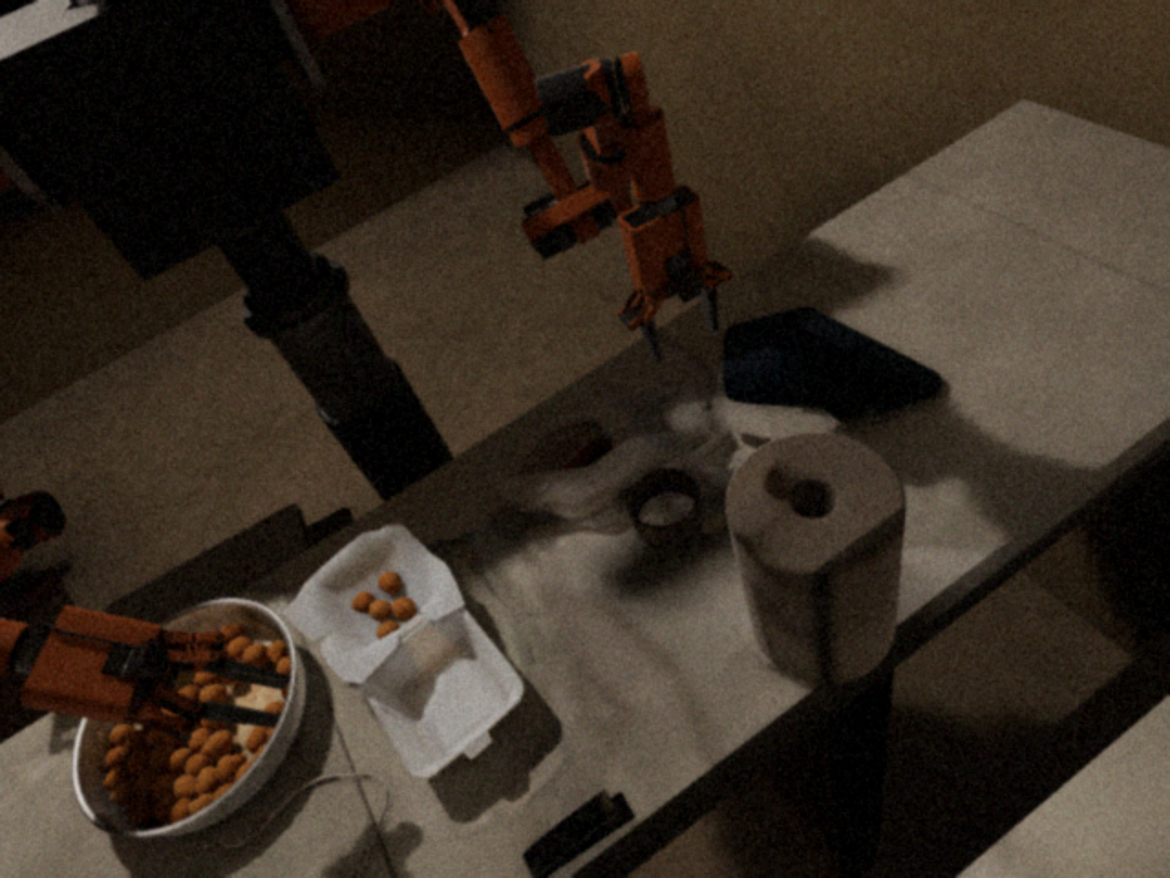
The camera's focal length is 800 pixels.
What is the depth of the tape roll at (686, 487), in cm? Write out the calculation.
Actual span ≈ 9.6 cm
Edge pixels: (653, 470), (679, 546)
Apparent span = sqrt((679 - 653)^2 + (546 - 470)^2) = 80 px
Distance from the camera = focal length * actual span / apparent span = 800 * 9.6 / 80 = 96.0 cm
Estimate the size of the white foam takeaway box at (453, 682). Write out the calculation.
Actual span ≈ 14.0 cm
Edge pixels: (387, 735), (497, 648)
Apparent span = sqrt((497 - 387)^2 + (735 - 648)^2) = 140 px
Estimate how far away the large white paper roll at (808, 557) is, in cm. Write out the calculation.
Actual span ≈ 13.5 cm
Edge pixels: (734, 557), (901, 557)
Apparent span = 901 - 734 = 167 px
Distance from the camera = focal length * actual span / apparent span = 800 * 13.5 / 167 = 64.7 cm
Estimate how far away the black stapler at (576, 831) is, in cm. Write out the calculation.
Actual span ≈ 10.7 cm
Edge pixels: (526, 866), (625, 799)
Apparent span = sqrt((625 - 526)^2 + (866 - 799)^2) = 120 px
Distance from the camera = focal length * actual span / apparent span = 800 * 10.7 / 120 = 71.3 cm
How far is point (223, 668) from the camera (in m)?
0.746
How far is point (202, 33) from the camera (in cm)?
87.4
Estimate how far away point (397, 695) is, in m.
0.891
